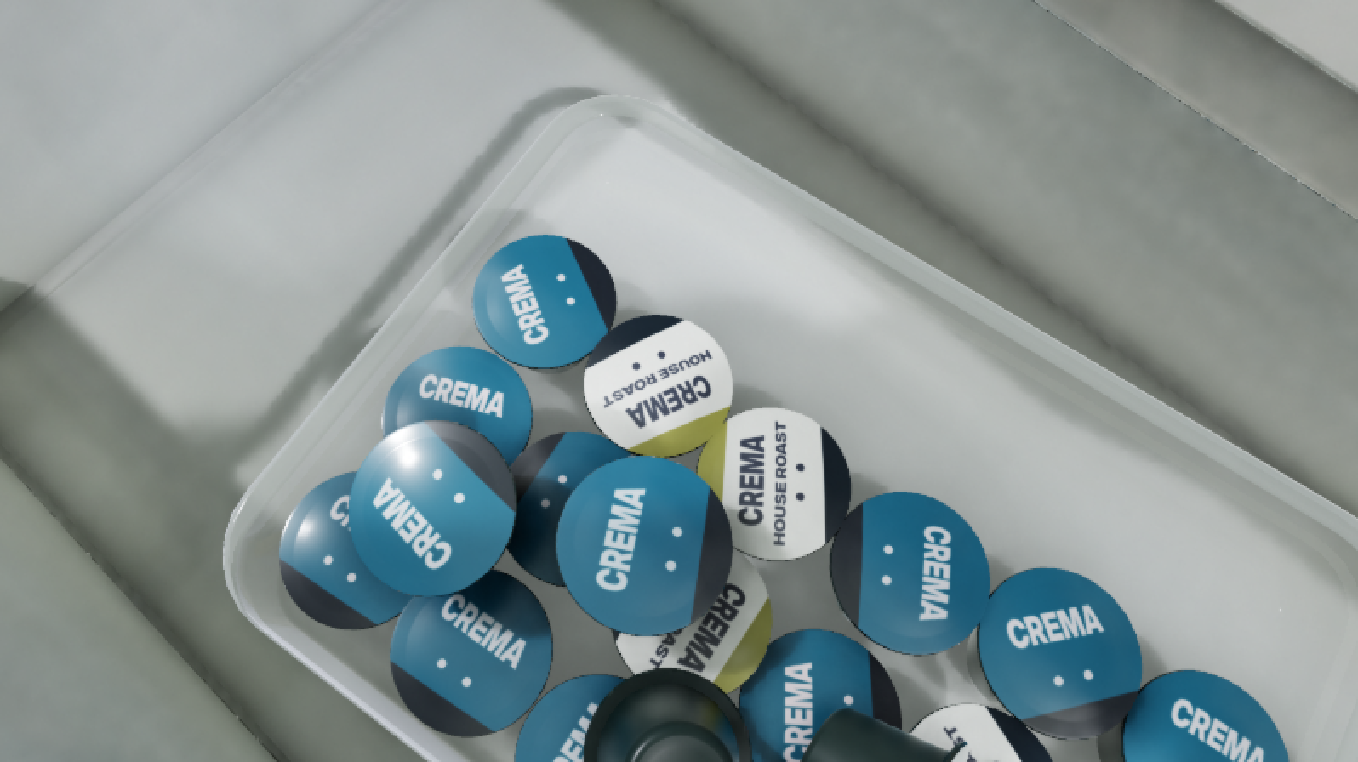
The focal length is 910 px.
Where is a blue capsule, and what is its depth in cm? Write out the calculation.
Pixel: (936, 565)
Opposite edges: (910, 491), (910, 654)
Apparent size = 654 − 491 = 163 px
Actual size ≈ 3.9 cm
Depth = focal length × actual size / apparent size = 910 × 3.9 / 163 = 21.8 cm
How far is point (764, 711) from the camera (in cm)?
21.4
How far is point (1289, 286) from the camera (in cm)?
21.9
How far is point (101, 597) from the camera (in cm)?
22.8
